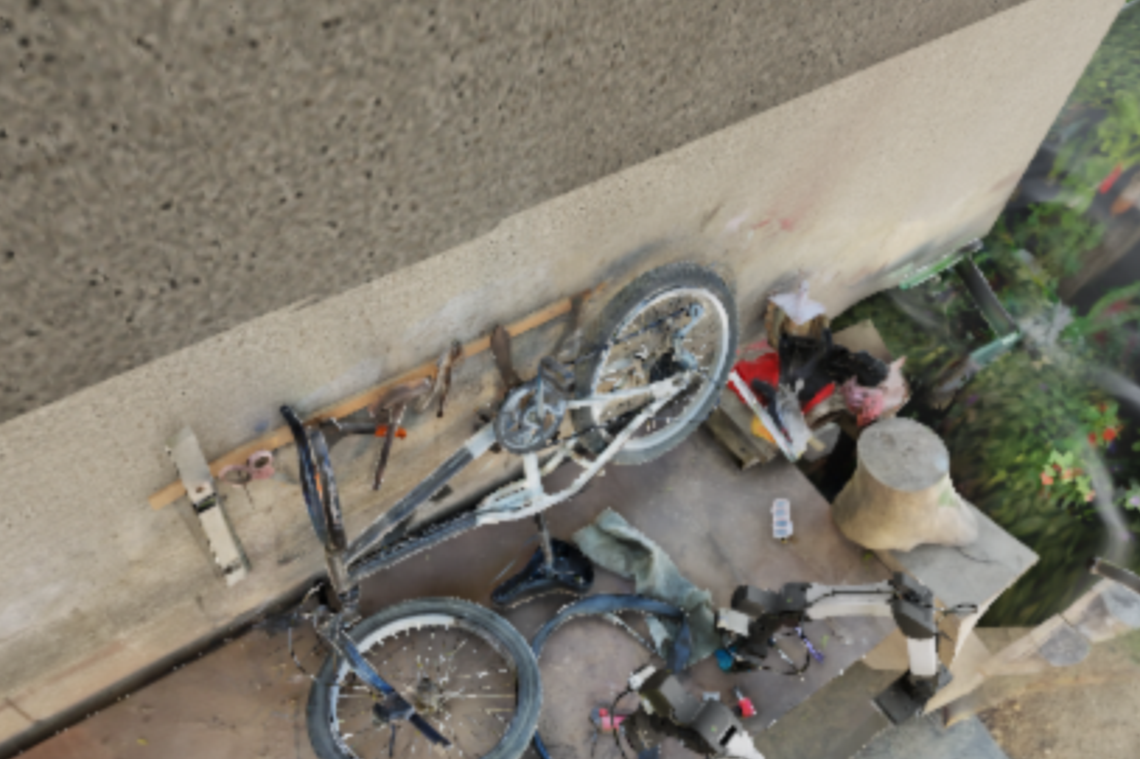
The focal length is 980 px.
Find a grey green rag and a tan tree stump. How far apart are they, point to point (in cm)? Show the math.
Grey green rag: at (634, 553), depth ≈ 238.6 cm
Tan tree stump: at (903, 488), depth ≈ 222.9 cm
Difference in the image plane ≈ 63.2 cm
Depth difference = 238.6 - 222.9 = 15.7 cm
Straight-line distance = sqrt(difference in the image plane^2 + depth difference^2) = sqrt(63.2^2 + 15.7^2) = 65.1 cm
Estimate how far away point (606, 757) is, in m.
2.111
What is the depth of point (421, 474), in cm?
223.3
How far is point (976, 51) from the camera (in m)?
2.455
